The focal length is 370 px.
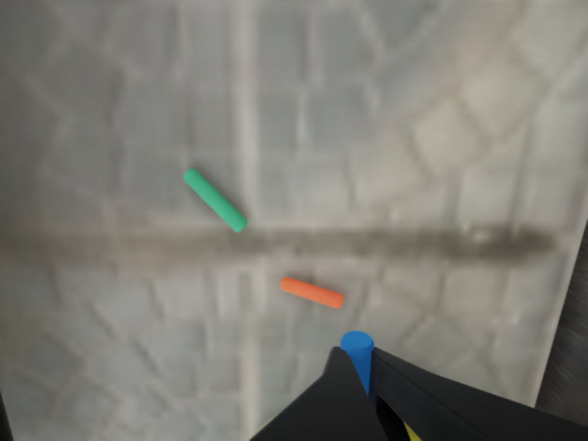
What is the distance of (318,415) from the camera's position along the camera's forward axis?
54 mm

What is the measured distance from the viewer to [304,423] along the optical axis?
5.1cm

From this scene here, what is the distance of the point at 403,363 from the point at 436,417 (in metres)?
0.027

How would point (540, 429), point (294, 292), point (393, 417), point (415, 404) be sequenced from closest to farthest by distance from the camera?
1. point (540, 429)
2. point (415, 404)
3. point (393, 417)
4. point (294, 292)

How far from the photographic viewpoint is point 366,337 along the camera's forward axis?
0.350 feet

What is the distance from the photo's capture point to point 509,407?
5.7 cm

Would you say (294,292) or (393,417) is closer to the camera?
(393,417)

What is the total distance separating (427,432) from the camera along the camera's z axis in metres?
0.065

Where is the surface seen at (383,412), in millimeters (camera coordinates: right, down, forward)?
(24, 51, 97)

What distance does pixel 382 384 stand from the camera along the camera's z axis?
92 mm

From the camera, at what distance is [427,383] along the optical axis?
7.1cm

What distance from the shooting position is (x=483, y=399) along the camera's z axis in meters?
0.061

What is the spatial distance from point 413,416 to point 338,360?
0.022 m

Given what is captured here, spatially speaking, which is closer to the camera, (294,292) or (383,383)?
(383,383)

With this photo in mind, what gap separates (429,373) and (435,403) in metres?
0.017

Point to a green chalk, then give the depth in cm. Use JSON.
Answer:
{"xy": [215, 197], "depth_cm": 20.8}

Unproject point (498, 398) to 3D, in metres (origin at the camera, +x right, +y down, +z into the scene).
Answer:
(0.034, 0.030, 0.062)

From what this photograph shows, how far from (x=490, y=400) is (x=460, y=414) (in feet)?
0.034
